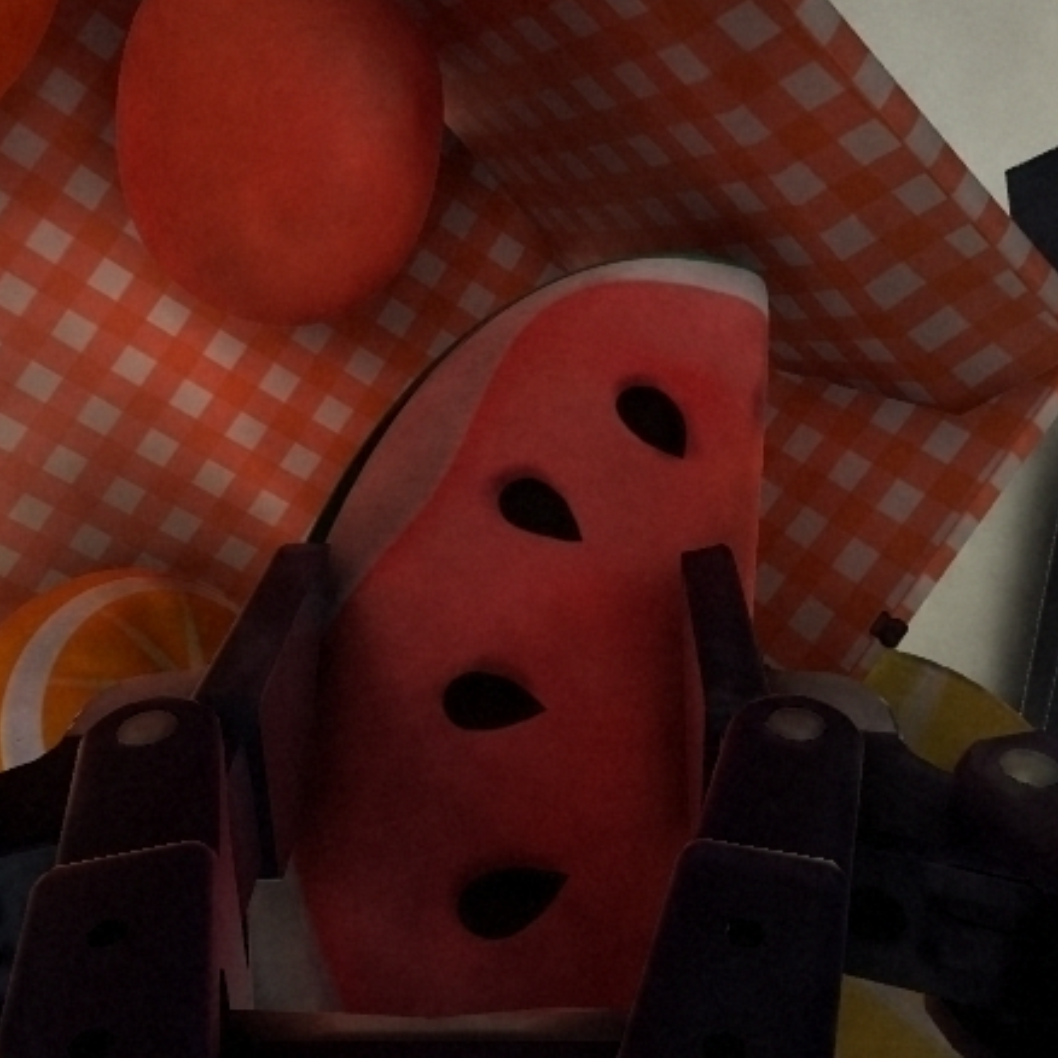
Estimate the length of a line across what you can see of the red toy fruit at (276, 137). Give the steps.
Real span: about 4.4 cm
Endpoints: (116, 105), (436, 169)
Span in the image = sqrt((436 - 116)^2 + (169 - 105)^2) = 326 px
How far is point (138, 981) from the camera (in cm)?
7.0
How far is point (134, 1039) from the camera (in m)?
0.07
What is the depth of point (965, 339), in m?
0.16
